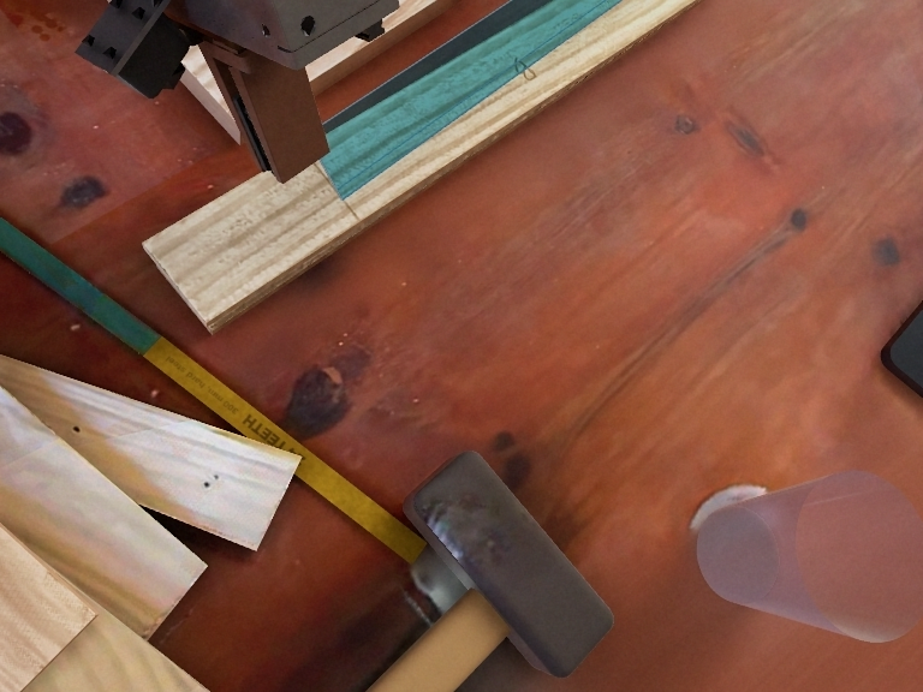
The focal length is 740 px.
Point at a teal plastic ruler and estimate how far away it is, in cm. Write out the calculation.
Location: (416, 95)
Endpoints: (442, 45), (482, 100)
Size in the image = √((482 - 442)² + (100 - 45)²) = 68 px
True size ≈ 3.4 cm
Distance from the camera = focal length · true size / size in the image = 740 · 3.4 / 68 = 37.0 cm
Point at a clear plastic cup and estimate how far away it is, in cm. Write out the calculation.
Location: (786, 558)
Endpoints: (810, 480), (810, 625)
Size in the image = 625 - 480 = 145 px
True size ≈ 6.3 cm
Distance from the camera = focal length · true size / size in the image = 740 · 6.3 / 145 = 32.2 cm
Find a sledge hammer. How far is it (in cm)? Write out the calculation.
Location: (481, 550)
Endpoints: (384, 671), (547, 534)
Size in the image = √((547 - 384)² + (671 - 534)²) = 213 px
True size ≈ 9.4 cm
Distance from the camera = focal length · true size / size in the image = 740 · 9.4 / 213 = 32.7 cm
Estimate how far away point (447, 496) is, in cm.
33.0
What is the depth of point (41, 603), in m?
0.287
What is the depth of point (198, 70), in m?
0.373
